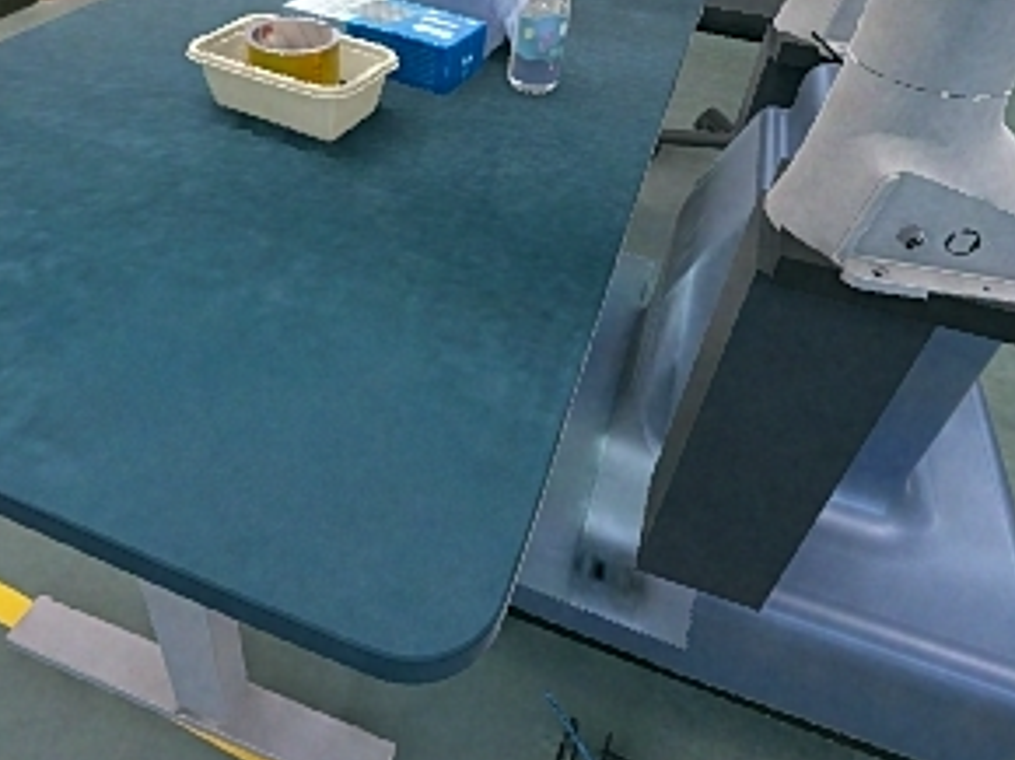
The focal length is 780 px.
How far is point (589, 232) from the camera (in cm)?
65.6
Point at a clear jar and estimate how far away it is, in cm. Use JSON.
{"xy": [551, 8], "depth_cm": 80.2}
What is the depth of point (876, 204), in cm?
56.8
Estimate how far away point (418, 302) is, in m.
0.568
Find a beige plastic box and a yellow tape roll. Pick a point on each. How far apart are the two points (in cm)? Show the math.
Beige plastic box: pixel (302, 106), depth ≈ 72.8 cm
Yellow tape roll: pixel (302, 57), depth ≈ 72.0 cm
Offset in the image plane ≈ 4.3 cm
Depth offset = 72.8 - 72.0 = 0.8 cm
Distance = √(offset in the image plane² + depth offset²) = √(4.3² + 0.8²) = 4.4 cm
